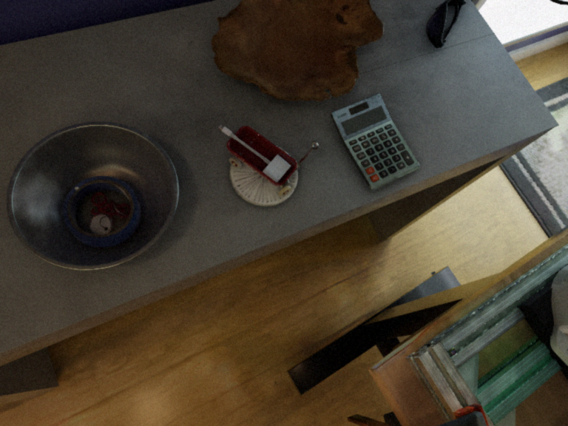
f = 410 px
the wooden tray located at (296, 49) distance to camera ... 72 centimeters
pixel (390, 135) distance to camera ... 68 centimeters
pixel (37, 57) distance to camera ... 64 centimeters
